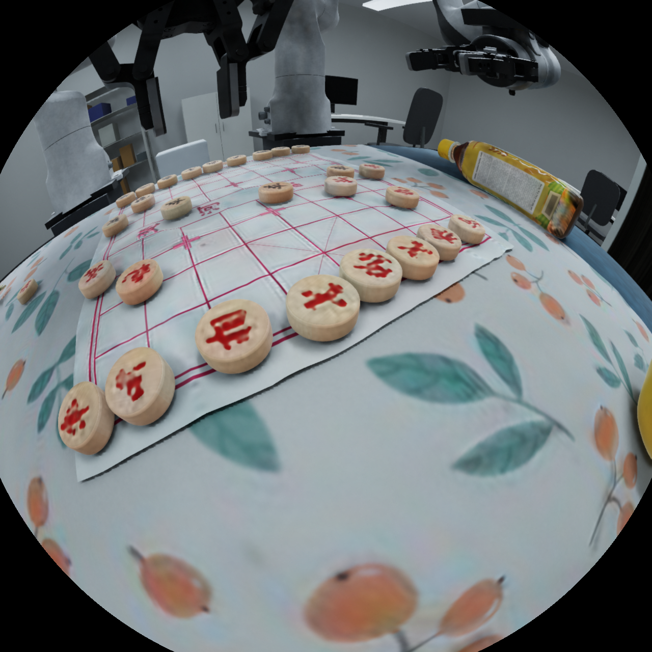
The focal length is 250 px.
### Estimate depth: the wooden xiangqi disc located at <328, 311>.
around 7.6 cm

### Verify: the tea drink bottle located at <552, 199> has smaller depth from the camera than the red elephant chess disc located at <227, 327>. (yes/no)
no

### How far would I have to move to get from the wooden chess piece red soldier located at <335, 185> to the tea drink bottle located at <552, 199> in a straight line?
around 22.9 cm

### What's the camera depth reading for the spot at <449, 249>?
around 10.7 cm

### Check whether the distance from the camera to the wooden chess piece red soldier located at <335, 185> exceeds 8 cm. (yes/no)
yes

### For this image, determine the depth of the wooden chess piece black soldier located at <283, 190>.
around 14.7 cm

